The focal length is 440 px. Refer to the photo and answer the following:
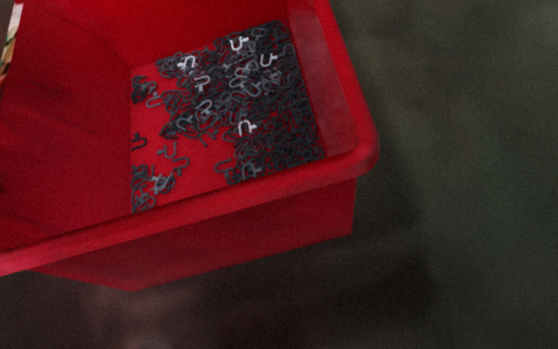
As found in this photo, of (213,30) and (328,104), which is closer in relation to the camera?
(328,104)

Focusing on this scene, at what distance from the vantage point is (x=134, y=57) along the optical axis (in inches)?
37.38

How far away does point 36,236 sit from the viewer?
1.863ft

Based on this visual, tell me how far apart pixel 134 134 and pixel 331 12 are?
51.2 centimetres

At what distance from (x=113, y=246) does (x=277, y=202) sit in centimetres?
20.3

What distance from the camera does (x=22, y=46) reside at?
2.187 ft

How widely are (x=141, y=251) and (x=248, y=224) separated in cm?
14.1

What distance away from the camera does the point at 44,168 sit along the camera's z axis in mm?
623

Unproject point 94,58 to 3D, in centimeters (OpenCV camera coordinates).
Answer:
(-35.6, -22.4, 84.7)

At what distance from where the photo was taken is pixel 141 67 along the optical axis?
3.173ft

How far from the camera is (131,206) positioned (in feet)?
2.58

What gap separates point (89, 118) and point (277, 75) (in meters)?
0.35

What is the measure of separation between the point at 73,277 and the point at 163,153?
30.3 centimetres

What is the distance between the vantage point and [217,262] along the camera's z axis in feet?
2.18

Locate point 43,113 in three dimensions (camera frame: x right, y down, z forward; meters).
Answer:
(-0.354, -0.091, 0.660)

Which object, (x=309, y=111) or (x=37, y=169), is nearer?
(x=37, y=169)

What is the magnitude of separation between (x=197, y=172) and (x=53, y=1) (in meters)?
0.40

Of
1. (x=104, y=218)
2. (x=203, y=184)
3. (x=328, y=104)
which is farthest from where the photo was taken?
(x=203, y=184)

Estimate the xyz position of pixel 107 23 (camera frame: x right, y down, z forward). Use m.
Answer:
(-0.346, -0.304, 0.882)

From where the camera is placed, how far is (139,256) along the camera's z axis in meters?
0.57

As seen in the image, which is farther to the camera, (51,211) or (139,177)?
(139,177)

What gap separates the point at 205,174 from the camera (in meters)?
0.78

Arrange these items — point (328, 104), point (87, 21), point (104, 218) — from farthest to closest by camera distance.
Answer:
point (87, 21)
point (104, 218)
point (328, 104)
